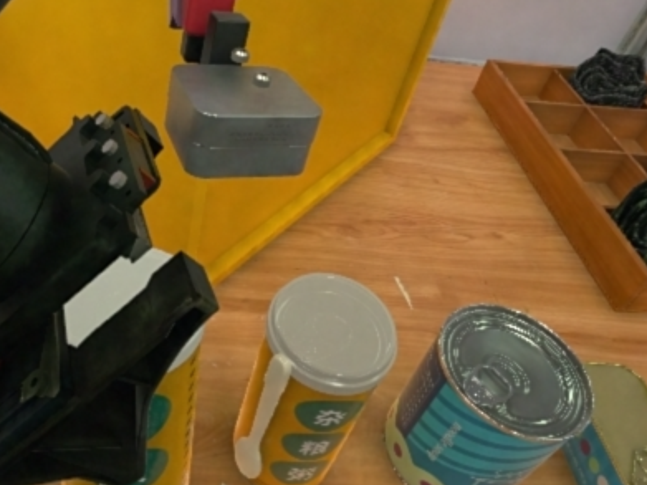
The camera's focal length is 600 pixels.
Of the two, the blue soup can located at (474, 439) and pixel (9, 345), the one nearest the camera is pixel (9, 345).
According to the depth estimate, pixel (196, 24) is 194 mm from the camera.
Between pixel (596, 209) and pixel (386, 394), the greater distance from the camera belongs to pixel (596, 209).
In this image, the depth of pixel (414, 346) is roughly 515 mm.
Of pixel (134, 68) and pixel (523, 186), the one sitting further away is pixel (523, 186).
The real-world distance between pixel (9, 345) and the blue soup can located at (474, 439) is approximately 269 mm.
